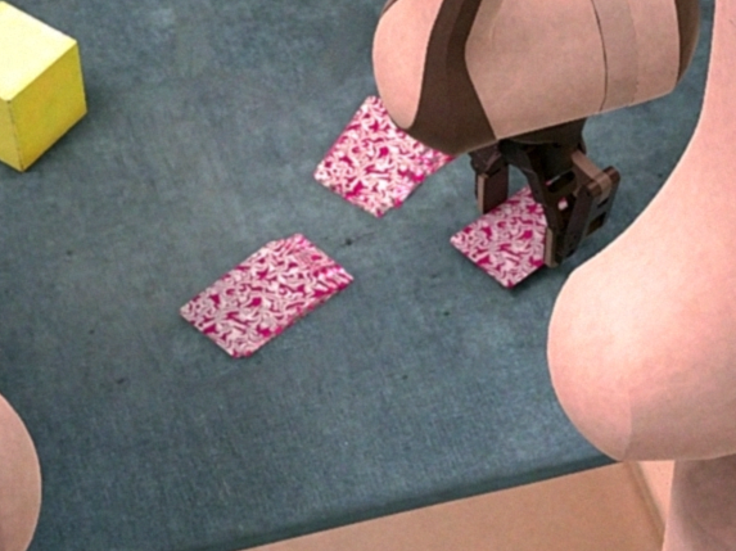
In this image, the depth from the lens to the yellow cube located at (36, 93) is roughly 1.71 meters.
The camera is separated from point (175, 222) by 1.71 meters.
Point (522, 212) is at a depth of 1.70 meters.
